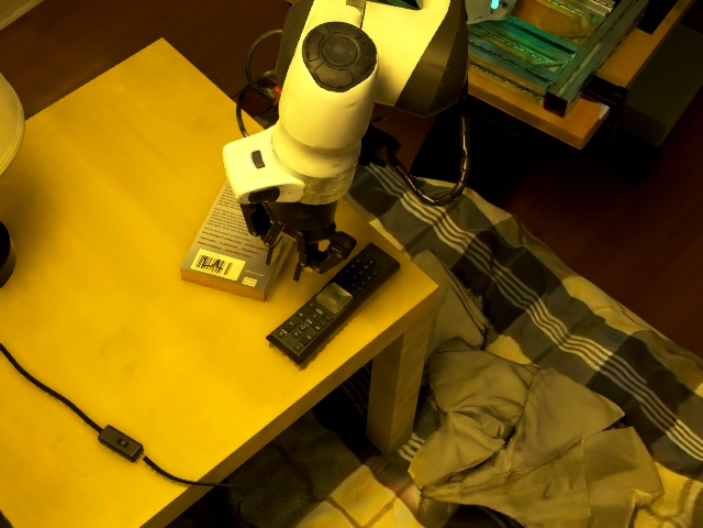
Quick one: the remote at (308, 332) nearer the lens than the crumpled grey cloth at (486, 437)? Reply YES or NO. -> YES.
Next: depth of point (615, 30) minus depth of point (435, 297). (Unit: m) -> ~0.46 meters.
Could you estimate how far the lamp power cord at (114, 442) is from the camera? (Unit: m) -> ~1.26 meters.
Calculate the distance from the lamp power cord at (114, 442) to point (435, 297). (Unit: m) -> ~0.42 meters.
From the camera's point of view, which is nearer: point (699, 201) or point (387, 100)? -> Point (387, 100).
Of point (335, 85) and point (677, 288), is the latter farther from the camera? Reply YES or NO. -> YES.
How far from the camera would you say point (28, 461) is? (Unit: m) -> ~1.26 meters.
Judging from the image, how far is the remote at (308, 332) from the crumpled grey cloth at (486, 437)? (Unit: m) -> ~0.44 meters.
